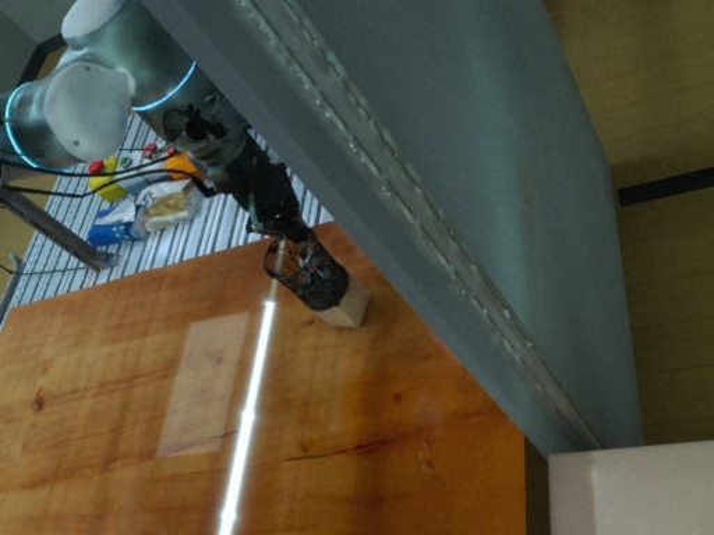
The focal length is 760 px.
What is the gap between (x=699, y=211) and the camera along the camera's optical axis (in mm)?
1843

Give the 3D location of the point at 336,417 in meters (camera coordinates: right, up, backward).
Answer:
(-0.029, -0.218, -1.097)

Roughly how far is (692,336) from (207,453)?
110.9 cm

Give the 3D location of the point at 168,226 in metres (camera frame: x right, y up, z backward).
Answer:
(-0.397, 0.086, -1.588)

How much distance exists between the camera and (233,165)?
972mm

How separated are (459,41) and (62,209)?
1230 mm

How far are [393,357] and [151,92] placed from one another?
502 millimetres

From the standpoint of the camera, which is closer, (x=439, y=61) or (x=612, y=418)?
(x=439, y=61)

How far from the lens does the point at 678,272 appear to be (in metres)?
1.78

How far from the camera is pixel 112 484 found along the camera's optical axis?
1252mm

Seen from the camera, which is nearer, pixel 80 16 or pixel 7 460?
pixel 80 16

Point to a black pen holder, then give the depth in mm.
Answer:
(331, 289), 1104 mm

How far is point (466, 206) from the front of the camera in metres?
0.88

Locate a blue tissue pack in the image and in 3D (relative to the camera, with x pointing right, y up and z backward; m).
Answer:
[105,227], at (-0.543, 0.086, -1.631)

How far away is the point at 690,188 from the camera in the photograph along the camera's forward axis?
6.149ft

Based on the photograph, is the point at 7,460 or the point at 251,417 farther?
the point at 7,460

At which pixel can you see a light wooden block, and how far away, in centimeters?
[333, 316], 116.5 centimeters

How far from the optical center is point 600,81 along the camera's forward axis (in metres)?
2.24

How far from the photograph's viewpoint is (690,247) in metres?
1.80

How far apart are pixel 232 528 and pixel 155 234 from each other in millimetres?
721
